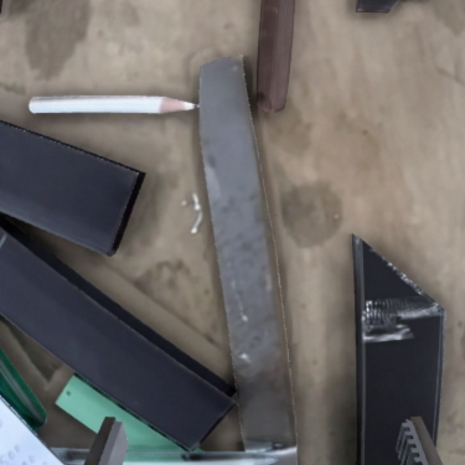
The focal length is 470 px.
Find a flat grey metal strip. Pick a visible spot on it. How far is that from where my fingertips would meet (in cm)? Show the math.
Where the fingertips would meet: pixel (263, 436), depth ≈ 14.8 cm
Flat grey metal strip: pixel (252, 227), depth ≈ 20.2 cm
Ahead = object depth − fingertip depth = 20.2 − 14.8 = 5.4 cm
Right of the fingertips ≈ -0.4 cm
Down from the fingertips ≈ -7.6 cm
Distance = √(ahead² + right² + down²) = √(5.4² + (-0.4)² + (-7.6)²) = 9.3 cm
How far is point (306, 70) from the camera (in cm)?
18.9
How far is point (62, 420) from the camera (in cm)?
23.2
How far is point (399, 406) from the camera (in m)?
0.214
